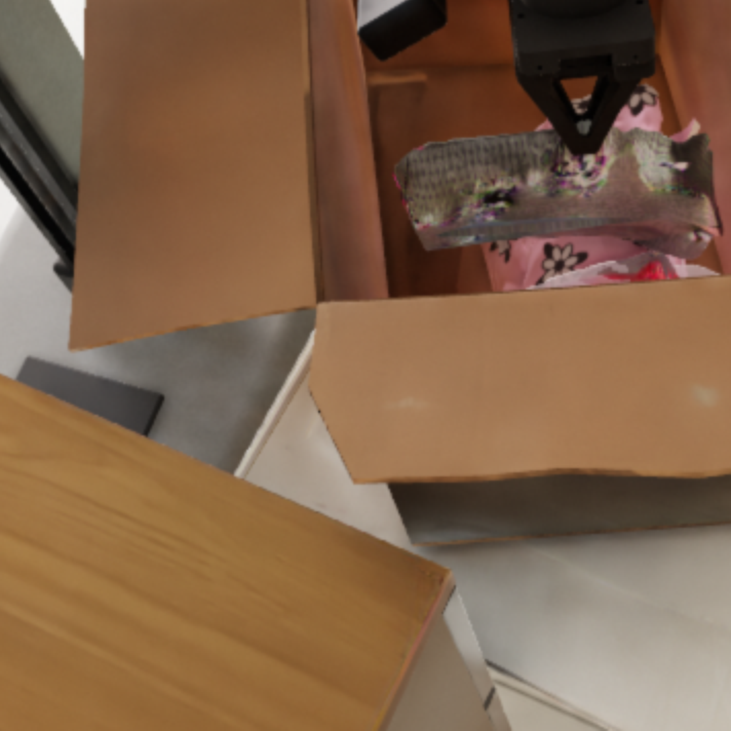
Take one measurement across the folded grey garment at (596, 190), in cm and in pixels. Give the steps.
Physical size: about 18.2 cm
Edges: (396, 183), (714, 195)
Size in the image = sqrt((714 - 396)^2 + (195 - 183)^2) = 318 px
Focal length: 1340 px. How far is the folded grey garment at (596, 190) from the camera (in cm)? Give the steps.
Depth = focal length * physical size / size in the image = 1340 * 18.2 / 318 = 76.7 cm
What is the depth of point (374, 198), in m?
0.978
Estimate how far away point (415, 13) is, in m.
0.646
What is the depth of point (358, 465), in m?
0.510
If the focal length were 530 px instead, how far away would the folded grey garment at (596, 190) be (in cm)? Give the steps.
Depth = focal length * physical size / size in the image = 530 * 18.2 / 318 = 30.3 cm
